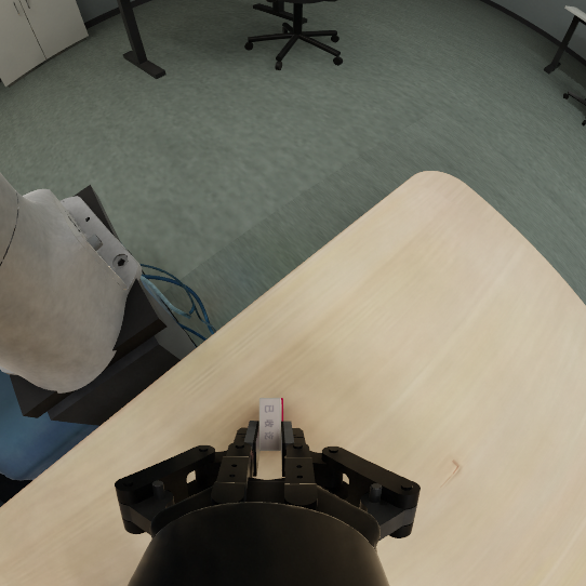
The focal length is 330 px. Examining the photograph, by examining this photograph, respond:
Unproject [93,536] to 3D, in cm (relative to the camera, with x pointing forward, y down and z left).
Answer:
(20.5, 21.9, 17.5)

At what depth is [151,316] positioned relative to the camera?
26.8 centimetres

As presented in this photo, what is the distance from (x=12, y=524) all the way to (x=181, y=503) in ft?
0.980

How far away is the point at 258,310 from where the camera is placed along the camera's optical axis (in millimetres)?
295

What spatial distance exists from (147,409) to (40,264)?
0.495ft

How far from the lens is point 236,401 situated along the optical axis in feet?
0.864

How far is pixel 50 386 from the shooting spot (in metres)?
0.230

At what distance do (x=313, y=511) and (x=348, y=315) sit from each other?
0.749 ft

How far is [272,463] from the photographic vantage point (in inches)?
9.61

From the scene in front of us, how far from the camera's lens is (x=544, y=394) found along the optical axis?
265 mm

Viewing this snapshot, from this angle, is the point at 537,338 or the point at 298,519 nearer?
the point at 298,519

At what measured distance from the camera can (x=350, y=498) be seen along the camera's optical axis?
13.5cm

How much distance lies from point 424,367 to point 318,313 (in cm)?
10.8

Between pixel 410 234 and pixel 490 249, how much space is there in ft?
0.327

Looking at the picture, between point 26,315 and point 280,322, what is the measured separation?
7.98 inches

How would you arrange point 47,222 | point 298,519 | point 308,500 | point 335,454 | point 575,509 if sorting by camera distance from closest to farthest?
point 298,519
point 308,500
point 335,454
point 47,222
point 575,509

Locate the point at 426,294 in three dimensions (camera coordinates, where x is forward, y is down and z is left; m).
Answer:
(0.305, 0.002, -0.129)

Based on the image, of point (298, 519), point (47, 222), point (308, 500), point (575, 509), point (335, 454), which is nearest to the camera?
point (298, 519)

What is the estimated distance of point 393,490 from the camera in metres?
0.116

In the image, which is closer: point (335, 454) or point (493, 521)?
point (335, 454)

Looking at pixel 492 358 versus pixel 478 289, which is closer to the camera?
pixel 492 358

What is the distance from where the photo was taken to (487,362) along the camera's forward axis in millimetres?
279

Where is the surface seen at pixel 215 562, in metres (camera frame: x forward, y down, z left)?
(0.052, 0.055, 0.015)
